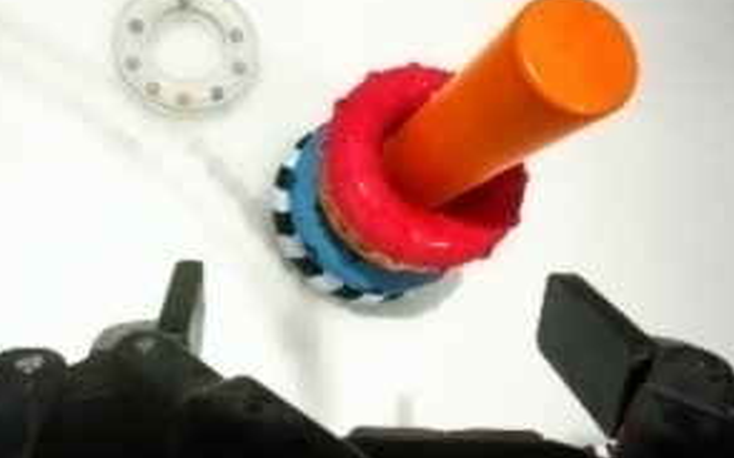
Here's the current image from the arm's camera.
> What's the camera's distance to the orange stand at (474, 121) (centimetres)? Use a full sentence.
The range from the camera to the orange stand at (474, 121) is 21.2cm.
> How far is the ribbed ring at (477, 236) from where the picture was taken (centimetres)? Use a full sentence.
From the viewpoint of this photo, the ribbed ring at (477, 236) is 27.2cm away.
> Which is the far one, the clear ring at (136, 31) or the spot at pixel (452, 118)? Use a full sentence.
Given the clear ring at (136, 31) and the spot at pixel (452, 118), the farther one from the lens is the clear ring at (136, 31).
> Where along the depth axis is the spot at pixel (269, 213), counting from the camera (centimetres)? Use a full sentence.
In this image, the depth of the spot at pixel (269, 213) is roughly 34.7cm.
